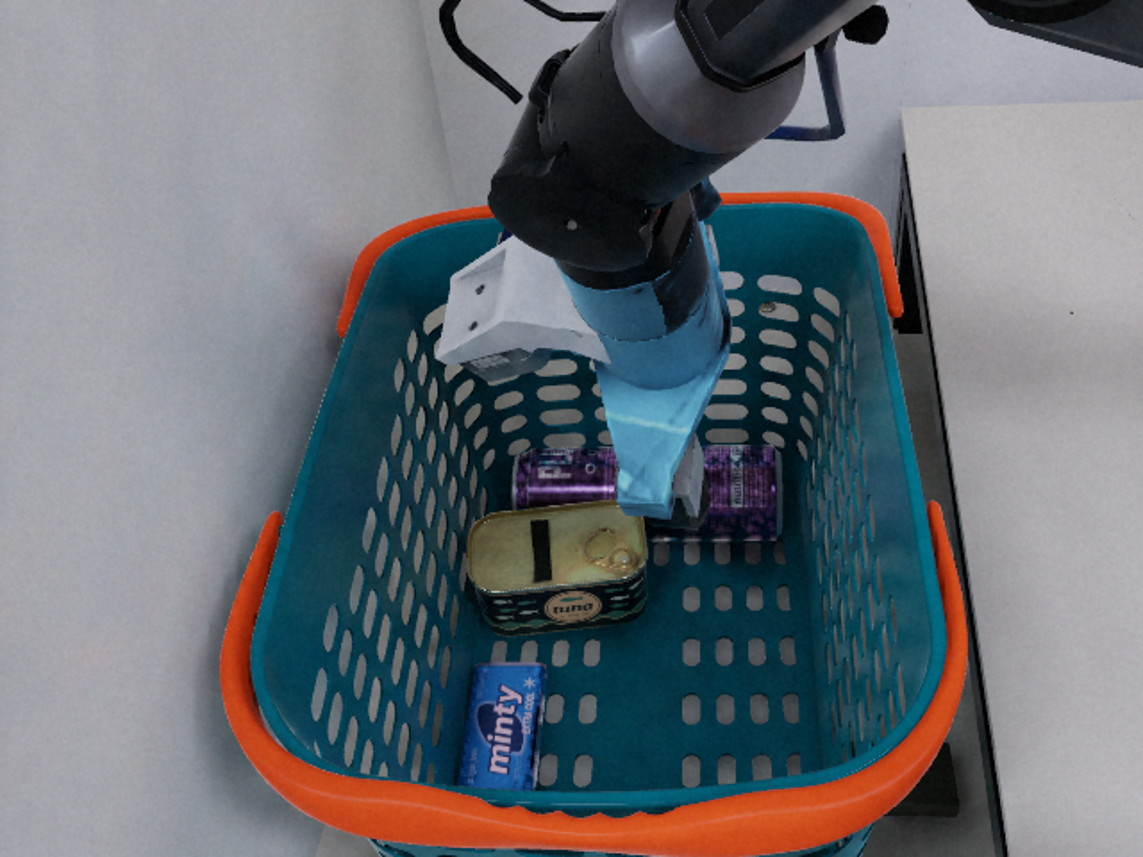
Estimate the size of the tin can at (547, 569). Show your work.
Real span ≈ 10.0 cm
Endpoints: (467, 578), (648, 558)
Apparent span = sqrt((648 - 467)^2 + (578 - 558)^2) = 182 px
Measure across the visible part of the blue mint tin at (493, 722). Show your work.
Real span ≈ 4.0 cm
Endpoints: (466, 720), (540, 728)
Apparent span = sqrt((540 - 466)^2 + (728 - 720)^2) = 74 px
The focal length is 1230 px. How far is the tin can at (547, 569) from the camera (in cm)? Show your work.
Distance = focal length * real span / apparent span = 1230 * 10.0 / 182 = 67.6 cm
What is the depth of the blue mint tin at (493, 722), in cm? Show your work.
Distance = focal length * real span / apparent span = 1230 * 4.0 / 74 = 66.5 cm
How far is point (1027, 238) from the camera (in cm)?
68.8
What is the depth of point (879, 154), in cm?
83.1
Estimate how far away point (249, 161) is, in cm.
53.2
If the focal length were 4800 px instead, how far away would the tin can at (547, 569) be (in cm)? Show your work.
Distance = focal length * real span / apparent span = 4800 * 10.0 / 182 = 263.7 cm
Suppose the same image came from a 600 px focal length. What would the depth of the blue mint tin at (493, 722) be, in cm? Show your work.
Distance = focal length * real span / apparent span = 600 * 4.0 / 74 = 32.4 cm
